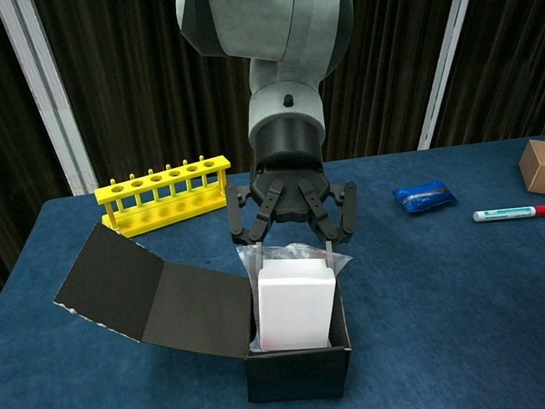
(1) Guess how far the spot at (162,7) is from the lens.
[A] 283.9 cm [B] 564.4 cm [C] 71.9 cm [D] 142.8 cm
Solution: [C] 71.9 cm
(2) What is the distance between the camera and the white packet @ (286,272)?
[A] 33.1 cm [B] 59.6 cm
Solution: [A] 33.1 cm
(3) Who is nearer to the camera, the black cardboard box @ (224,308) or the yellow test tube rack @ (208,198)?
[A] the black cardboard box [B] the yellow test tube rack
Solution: [A] the black cardboard box
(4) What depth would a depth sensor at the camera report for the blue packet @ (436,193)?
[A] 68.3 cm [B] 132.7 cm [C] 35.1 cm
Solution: [A] 68.3 cm
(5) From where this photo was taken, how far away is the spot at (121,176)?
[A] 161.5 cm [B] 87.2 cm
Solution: [B] 87.2 cm
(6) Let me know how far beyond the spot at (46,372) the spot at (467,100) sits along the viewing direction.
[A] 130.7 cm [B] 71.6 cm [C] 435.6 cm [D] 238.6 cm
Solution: [B] 71.6 cm
